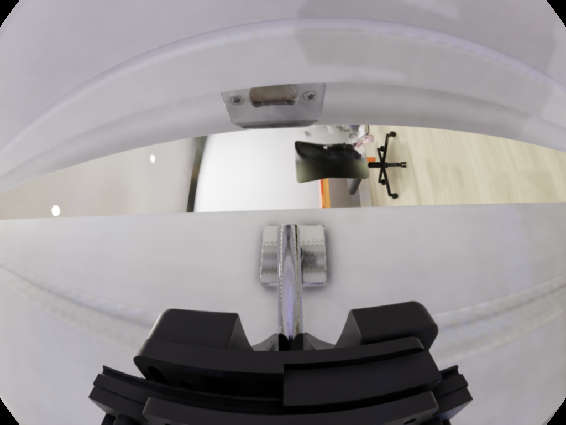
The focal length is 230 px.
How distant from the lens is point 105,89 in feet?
0.278

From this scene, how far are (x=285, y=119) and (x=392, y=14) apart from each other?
8.9 centimetres

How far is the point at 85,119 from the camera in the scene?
10.2cm

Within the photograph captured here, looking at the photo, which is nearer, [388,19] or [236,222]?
[388,19]

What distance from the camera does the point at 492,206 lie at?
232 mm

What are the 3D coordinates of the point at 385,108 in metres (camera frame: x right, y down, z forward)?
(0.063, -0.063, 0.124)

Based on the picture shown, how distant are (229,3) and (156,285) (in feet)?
0.878

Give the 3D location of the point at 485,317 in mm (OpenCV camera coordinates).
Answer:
(232, 120, 176)

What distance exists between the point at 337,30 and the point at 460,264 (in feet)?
0.844

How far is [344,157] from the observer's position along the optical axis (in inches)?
76.14

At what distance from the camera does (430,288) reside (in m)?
0.198

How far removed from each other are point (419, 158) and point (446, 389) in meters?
1.913

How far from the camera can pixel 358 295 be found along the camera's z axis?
208 mm

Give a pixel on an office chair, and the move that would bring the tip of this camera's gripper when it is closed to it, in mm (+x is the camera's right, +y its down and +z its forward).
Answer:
(326, 165), offset (369, -483, 1785)

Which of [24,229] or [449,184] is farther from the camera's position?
[449,184]

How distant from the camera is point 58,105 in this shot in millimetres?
85

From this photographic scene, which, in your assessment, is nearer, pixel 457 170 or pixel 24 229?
pixel 24 229

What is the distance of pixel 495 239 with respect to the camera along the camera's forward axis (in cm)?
20.9
